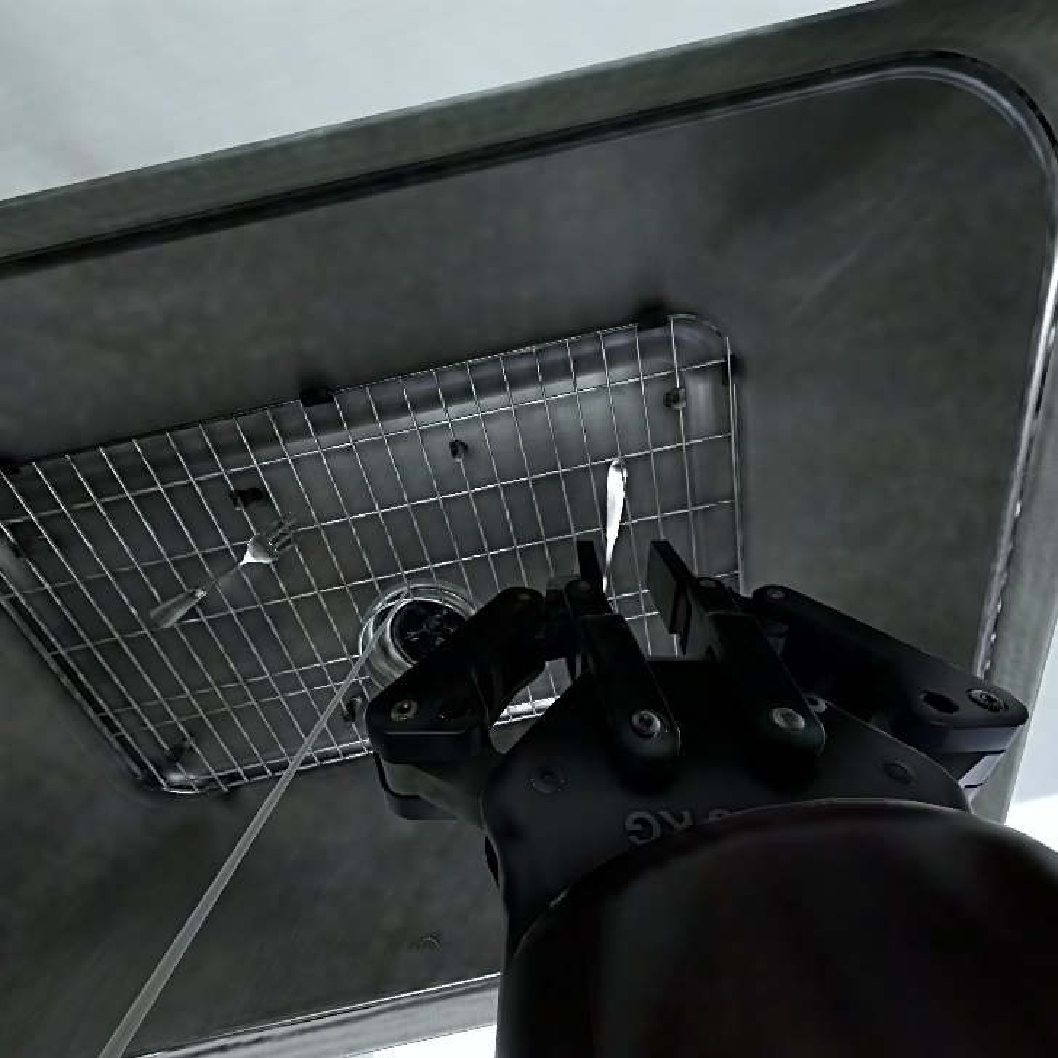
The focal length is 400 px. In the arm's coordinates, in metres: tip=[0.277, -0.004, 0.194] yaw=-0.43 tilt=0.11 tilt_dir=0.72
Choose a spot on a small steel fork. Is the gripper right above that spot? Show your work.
Small steel fork: pixel (256, 544)
Spot straight below the gripper: (568, 478)
Offset right in the image ≈ -0.274 m
Offset up in the image ≈ -0.051 m
Image right, in the arm's axes = (cos(yaw), sin(yaw)) = (cos(-0.43), sin(-0.43)) = (0.909, -0.417)
Image up, in the arm's axes = (-sin(yaw), cos(yaw)) = (0.417, 0.909)
Move = offset right × image right + offset up × image up = -0.274 × (0.909, -0.417) + (-0.051) × (0.417, 0.909) = (-0.270, 0.068) m
Target = tip + move = (0.277, -0.004) + (-0.270, 0.068) = (0.007, 0.064) m
Distance to move = √((-0.270)² + 0.068²) = 0.278 m
Lined up (within 0.02 m)? 0.278 ≥ 0.02, so no
